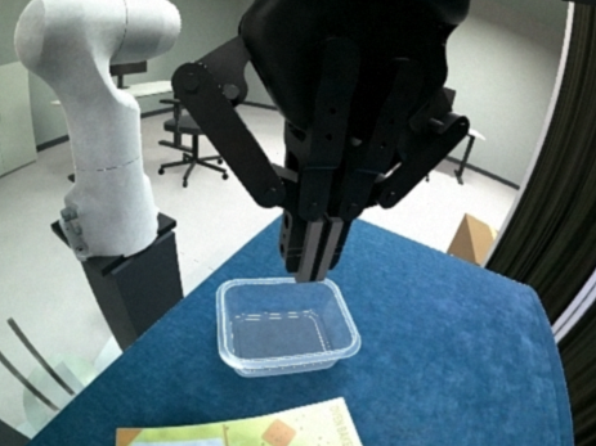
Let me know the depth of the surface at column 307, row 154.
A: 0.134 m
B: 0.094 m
B

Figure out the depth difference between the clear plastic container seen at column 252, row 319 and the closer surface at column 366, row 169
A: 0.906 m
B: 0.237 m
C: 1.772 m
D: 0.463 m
B

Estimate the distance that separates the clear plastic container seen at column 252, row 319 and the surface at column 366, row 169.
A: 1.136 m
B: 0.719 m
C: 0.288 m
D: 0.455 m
C

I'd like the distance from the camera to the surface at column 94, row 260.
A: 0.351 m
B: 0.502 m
A

